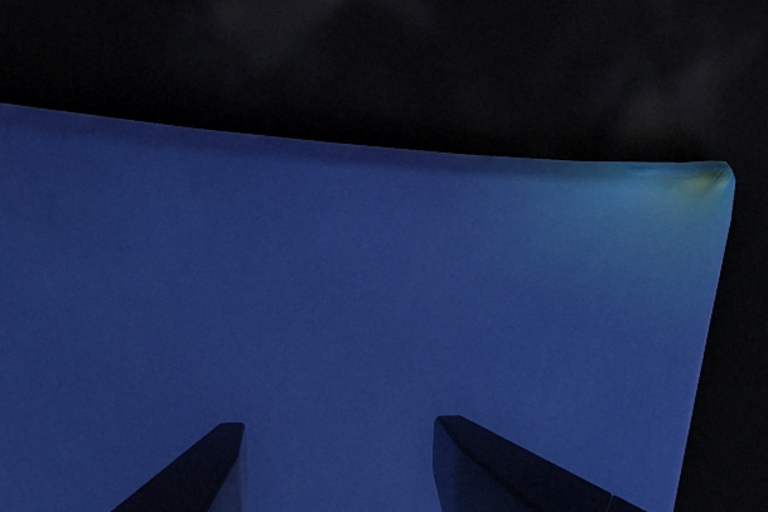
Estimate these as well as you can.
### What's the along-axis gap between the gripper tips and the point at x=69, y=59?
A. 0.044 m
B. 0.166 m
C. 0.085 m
A

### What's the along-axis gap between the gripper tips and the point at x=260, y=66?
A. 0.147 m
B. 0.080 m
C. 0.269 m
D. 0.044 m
D

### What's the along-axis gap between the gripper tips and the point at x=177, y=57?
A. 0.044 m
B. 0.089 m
A

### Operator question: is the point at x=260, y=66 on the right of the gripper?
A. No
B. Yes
A

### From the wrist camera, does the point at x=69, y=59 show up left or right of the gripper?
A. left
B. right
A

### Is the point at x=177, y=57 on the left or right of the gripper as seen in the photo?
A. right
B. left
B

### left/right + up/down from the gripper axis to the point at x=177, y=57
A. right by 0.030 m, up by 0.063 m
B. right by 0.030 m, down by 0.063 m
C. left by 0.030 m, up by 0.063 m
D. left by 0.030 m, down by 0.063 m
C

